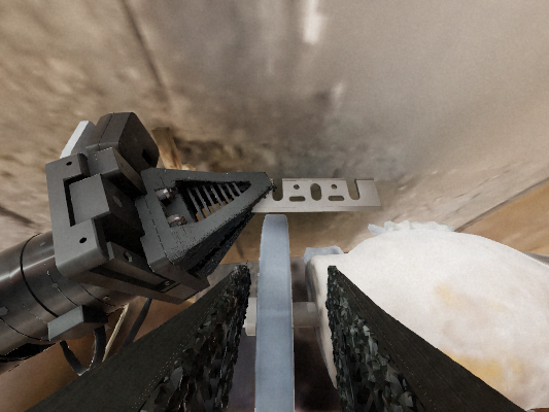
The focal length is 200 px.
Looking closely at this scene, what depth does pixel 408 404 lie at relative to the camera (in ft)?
0.107

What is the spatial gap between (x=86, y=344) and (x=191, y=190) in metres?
0.336

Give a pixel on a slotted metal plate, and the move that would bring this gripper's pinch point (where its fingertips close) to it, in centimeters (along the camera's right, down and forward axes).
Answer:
(369, 190), offset (6.5, -4.5, 5.4)

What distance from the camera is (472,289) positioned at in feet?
0.310

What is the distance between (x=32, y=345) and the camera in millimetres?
118

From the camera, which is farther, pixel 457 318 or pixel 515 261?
pixel 515 261

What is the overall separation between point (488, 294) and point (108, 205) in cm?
18.1

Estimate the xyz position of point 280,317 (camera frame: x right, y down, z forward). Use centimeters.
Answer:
(0.3, 4.5, 8.2)

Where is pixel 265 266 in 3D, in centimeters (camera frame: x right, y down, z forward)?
(-0.3, 2.8, 9.4)

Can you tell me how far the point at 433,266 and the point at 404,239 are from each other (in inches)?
1.10

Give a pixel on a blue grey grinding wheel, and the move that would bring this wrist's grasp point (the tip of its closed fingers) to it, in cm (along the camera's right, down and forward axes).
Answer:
[271,389], offset (-0.7, 3.5, -1.9)

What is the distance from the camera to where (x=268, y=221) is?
0.123 m

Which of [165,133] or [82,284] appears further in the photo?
[165,133]

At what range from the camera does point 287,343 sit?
79 mm

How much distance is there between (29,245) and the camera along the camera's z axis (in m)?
0.109

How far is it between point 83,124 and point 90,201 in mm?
91

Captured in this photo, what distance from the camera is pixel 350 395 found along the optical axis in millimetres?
61

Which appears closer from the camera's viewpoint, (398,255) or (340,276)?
(340,276)

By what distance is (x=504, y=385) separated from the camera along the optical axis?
3.21 inches
